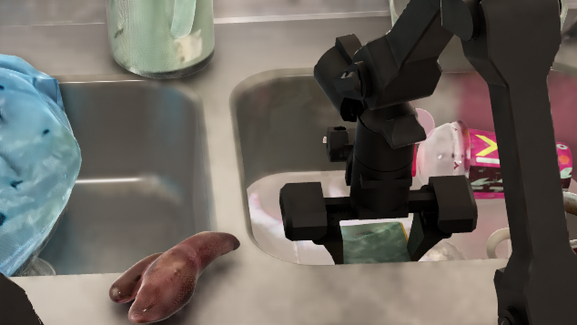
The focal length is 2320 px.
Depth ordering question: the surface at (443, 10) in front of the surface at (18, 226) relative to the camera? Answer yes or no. yes
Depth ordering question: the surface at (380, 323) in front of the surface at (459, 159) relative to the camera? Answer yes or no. yes
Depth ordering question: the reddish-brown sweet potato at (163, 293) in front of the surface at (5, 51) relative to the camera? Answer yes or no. yes
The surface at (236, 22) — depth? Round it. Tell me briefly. The range from the camera to the surface at (236, 22) is 2.5 m.
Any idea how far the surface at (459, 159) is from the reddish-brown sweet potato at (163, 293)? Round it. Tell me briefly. Straight-line distance, the surface at (459, 159) to the reddish-brown sweet potato at (163, 293): 0.5 m.
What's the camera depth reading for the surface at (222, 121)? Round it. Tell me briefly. Measured from the camera, the surface at (222, 121) is 2.4 m away.
